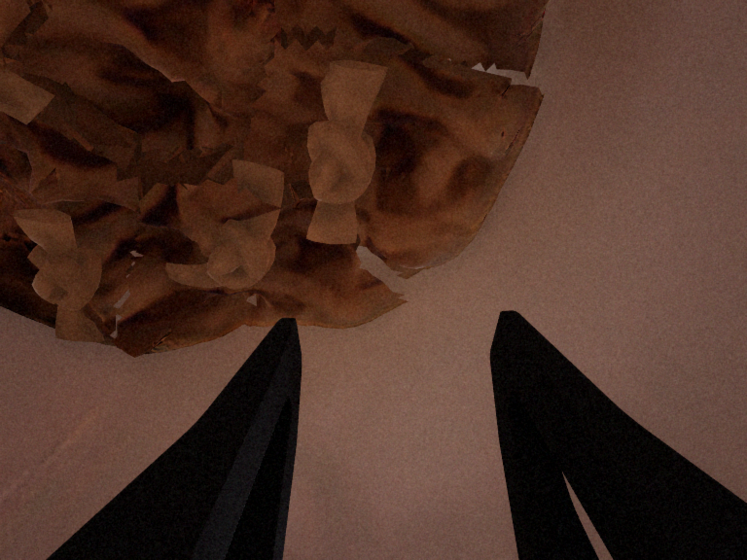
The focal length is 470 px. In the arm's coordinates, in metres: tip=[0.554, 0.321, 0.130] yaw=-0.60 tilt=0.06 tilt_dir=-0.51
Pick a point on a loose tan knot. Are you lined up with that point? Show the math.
Loose tan knot: at (54, 233)
Where the gripper would land: (371, 144)
Offset right in the image ≈ -0.115 m
Offset up in the image ≈ -0.027 m
Image right, in the arm's axes = (cos(yaw), sin(yaw)) = (cos(-0.60), sin(-0.60)) = (0.825, -0.565)
Image up, in the arm's axes = (-sin(yaw), cos(yaw)) = (0.565, 0.825)
Move = offset right × image right + offset up × image up = -0.115 × (0.825, -0.565) + (-0.027) × (0.565, 0.825) = (-0.110, 0.043) m
New position = tip + move = (0.554, 0.321) + (-0.110, 0.043) = (0.444, 0.364) m
Length of the move = √((-0.110)² + 0.043²) = 0.118 m
Lined up (within 0.02 m)? 0.118 ≥ 0.02, so no
